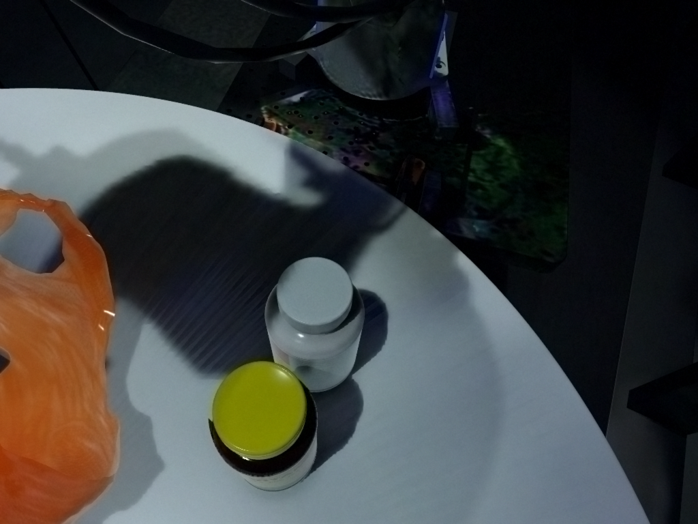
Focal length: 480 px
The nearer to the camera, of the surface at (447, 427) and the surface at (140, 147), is the surface at (447, 427).
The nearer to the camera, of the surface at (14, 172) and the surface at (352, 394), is the surface at (352, 394).
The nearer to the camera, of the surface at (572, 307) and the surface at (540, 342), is the surface at (540, 342).
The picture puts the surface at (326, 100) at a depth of 0.601 m.
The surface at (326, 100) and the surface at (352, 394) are 0.408 m apart.
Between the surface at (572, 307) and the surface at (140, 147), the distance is 1.478 m.
